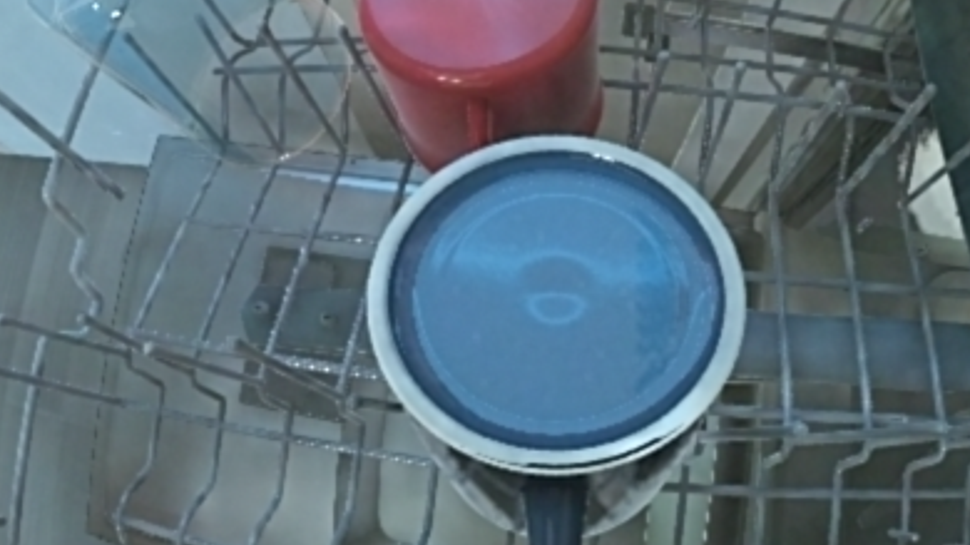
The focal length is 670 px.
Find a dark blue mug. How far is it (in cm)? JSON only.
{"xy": [491, 274], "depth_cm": 15.0}
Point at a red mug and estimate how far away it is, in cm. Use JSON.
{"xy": [446, 13], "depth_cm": 19.5}
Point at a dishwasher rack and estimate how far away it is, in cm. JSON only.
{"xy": [807, 352], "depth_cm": 24.6}
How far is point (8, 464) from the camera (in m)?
0.78
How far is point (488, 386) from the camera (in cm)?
13.6
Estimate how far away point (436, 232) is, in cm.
15.4
